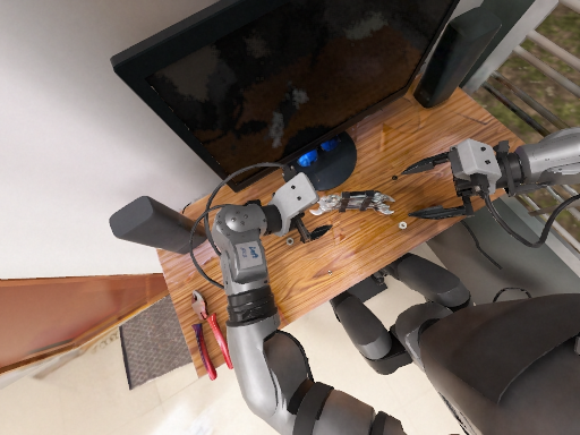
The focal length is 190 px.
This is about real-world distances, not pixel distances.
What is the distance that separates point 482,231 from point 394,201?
0.639 m

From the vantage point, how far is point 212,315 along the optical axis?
42.4cm

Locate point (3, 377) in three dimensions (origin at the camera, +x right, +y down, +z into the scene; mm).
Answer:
(-1585, 888, 1035)

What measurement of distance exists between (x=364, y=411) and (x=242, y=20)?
1.242 feet

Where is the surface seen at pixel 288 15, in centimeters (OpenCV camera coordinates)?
(-0.2, -21.0, 19.4)

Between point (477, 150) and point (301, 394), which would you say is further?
point (477, 150)

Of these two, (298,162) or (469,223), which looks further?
(469,223)

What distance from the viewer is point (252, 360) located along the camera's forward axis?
20.3 cm

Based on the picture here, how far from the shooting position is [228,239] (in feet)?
0.791

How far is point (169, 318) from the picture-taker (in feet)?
3.911

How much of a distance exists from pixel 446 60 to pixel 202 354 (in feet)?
2.702

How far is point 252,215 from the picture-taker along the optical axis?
0.266 meters

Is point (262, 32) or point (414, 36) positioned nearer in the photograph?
point (262, 32)

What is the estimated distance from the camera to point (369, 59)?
1.001 ft

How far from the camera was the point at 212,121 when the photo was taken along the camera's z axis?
0.252 m

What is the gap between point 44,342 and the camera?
95.8cm

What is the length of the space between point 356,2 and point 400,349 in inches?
24.81
